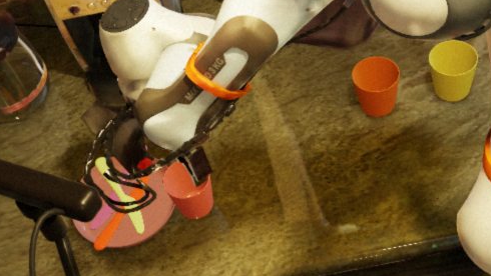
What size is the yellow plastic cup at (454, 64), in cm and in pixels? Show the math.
Real span ≈ 10.0 cm
Edges: (450, 41), (460, 99)
Apparent span = √((460 − 450)² + (99 − 41)²) = 59 px
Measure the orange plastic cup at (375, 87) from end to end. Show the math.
Real span ≈ 10.1 cm
Edges: (375, 57), (375, 117)
Apparent span = 117 − 57 = 60 px
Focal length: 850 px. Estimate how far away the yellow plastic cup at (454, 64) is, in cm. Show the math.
Depth = focal length × real span ÷ apparent span = 850 × 10.0 ÷ 59 = 144.1 cm
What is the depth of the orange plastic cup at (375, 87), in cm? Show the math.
Depth = focal length × real span ÷ apparent span = 850 × 10.1 ÷ 60 = 143.1 cm
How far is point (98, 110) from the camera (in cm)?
120.0
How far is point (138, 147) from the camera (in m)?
1.141
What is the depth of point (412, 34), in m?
0.736
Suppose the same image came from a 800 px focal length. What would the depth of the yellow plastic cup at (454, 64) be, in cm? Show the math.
Depth = focal length × real span ÷ apparent span = 800 × 10.0 ÷ 59 = 135.6 cm
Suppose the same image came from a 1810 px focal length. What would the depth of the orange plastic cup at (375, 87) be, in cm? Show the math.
Depth = focal length × real span ÷ apparent span = 1810 × 10.1 ÷ 60 = 304.7 cm
